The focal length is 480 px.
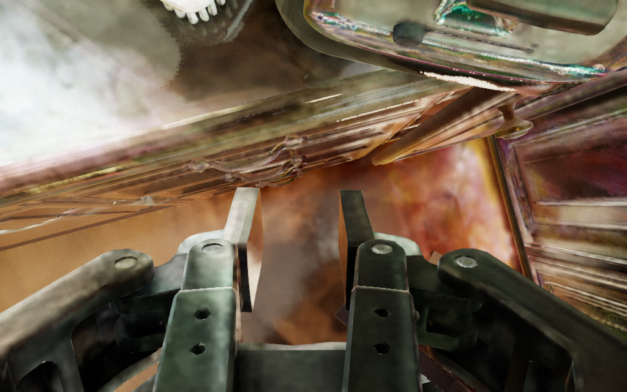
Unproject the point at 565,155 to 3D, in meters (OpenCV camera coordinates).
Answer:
(0.424, -0.069, 0.809)

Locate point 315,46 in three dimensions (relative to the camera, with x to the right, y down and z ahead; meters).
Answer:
(0.001, -0.073, 0.234)

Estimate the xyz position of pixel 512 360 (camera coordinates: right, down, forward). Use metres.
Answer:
(0.040, 0.033, 0.096)

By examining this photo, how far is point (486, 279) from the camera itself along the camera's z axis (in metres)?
0.102

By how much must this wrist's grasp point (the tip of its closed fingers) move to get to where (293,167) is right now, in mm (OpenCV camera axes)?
(-25, -49, 549)

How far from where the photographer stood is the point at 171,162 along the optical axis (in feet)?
0.866

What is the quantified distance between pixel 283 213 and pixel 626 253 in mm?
706

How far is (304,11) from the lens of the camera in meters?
0.196

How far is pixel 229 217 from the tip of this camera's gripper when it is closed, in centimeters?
3.2

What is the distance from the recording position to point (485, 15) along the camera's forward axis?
0.181 meters

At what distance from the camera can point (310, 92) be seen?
9.94 inches

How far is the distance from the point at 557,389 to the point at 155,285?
3.47 inches

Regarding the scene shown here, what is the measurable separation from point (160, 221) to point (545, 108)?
86.6cm

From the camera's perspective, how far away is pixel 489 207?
3.859 ft

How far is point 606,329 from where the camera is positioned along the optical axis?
8.7 cm

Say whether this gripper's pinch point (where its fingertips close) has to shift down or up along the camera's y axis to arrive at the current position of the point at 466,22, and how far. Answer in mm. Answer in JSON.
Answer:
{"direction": "up", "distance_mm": 73}

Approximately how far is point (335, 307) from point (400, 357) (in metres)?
1.119

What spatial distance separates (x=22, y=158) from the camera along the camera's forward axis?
249 mm

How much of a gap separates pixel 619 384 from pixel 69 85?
26.2cm

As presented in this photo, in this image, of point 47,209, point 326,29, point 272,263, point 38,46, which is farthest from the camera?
point 272,263

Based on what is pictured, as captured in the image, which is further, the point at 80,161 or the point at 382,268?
the point at 80,161

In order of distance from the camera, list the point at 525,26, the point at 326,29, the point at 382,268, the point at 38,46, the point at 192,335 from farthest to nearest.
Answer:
the point at 38,46
the point at 326,29
the point at 525,26
the point at 382,268
the point at 192,335

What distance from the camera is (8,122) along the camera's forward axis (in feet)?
0.818

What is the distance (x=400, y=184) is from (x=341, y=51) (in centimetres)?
96.6

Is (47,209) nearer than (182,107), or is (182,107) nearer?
(182,107)

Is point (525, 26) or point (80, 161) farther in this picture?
point (80, 161)

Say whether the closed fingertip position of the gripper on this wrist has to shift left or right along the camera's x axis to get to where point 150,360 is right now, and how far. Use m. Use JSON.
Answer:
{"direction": "left", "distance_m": 0.035}
